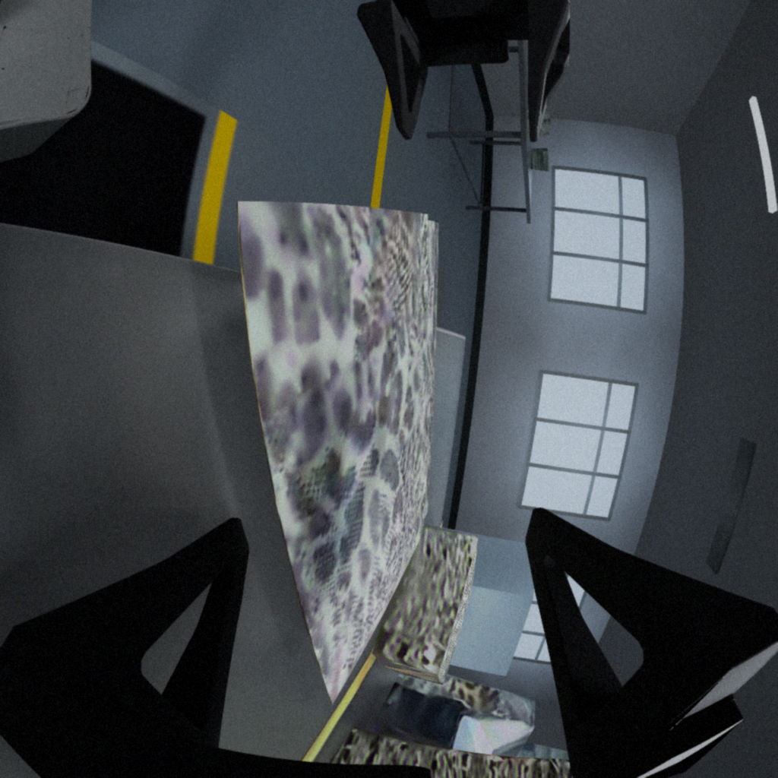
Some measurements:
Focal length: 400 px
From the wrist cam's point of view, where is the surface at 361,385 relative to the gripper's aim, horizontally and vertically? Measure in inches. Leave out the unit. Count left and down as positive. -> (0.3, -1.3)
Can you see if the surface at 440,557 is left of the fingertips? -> no
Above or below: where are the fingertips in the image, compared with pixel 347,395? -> below
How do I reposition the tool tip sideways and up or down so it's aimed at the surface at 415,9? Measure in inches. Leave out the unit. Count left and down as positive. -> (-0.7, -8.8)
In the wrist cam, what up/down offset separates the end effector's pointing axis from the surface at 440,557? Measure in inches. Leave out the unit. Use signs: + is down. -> 8.2
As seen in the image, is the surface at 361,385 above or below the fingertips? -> above
